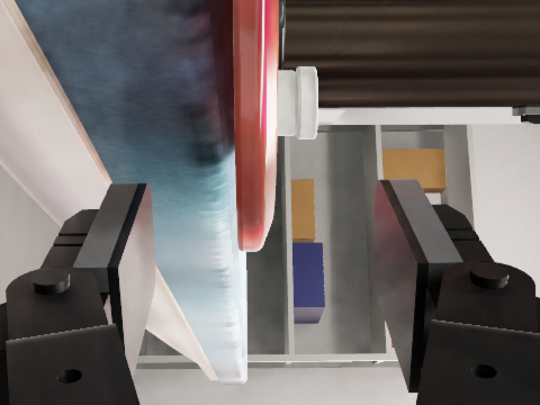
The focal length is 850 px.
Query: What's the distance from my viewpoint to the red round disc at pixel (261,145)?
A. 8.1 cm
B. 13.5 cm
Result: B
Query: Give me the depth of point (271,84).
A. 25.4 cm
B. 48.6 cm
C. 93.0 cm
D. 13.3 cm
Result: D
Query: Give me the range from the camera to point (71,358).
A. 18.3 cm
B. 12.7 cm
C. 26.4 cm
D. 8.8 cm
Result: D
Query: what depth is point (113,28) at
A. 4.3 cm
B. 13.9 cm
C. 7.7 cm
D. 25.1 cm
Result: B
Query: Depth ordering question: point (179,21) in front of point (16,378) relative to the camera?
A. Yes
B. No
Result: B
Query: How far away from the viewer does point (132,10) sit?
A. 20.1 cm
B. 8.9 cm
C. 13.3 cm
D. 30.2 cm
Result: C
Query: What's the distance to point (240,80) from the camera position?
A. 7.4 cm
B. 22.2 cm
C. 38.4 cm
D. 12.9 cm
Result: D
Query: how far is the red round disc at pixel (261,145) from point (132,10) in real life
A. 2.9 cm
B. 1.4 cm
C. 0.7 cm
Result: A
